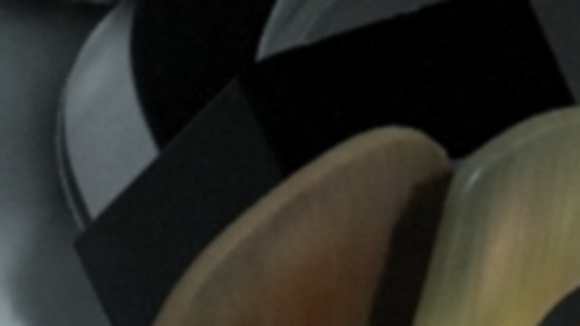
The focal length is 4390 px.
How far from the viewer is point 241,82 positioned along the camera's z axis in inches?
29.47

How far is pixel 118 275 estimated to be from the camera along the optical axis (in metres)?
0.80

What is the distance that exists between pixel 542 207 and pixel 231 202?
0.17 metres

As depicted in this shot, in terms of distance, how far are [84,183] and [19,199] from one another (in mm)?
17

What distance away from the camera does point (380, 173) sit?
59.3 centimetres

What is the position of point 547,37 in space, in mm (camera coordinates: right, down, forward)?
(43, -21, 734)

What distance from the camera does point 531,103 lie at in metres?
0.77

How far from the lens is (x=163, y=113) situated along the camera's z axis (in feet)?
2.78

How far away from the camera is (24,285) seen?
2.867 ft

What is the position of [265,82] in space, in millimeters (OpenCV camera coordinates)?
(-4, -14, 746)

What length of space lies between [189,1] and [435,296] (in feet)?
0.92

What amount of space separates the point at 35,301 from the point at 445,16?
0.14 meters

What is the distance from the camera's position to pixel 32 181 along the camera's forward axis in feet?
2.90

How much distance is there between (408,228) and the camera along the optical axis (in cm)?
60.6

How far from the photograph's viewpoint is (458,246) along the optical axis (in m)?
0.58

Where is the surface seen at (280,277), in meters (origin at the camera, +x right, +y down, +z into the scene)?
(-0.001, 0.015, 0.589)

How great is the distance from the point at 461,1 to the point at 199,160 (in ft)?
0.17

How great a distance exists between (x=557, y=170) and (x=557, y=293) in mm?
24
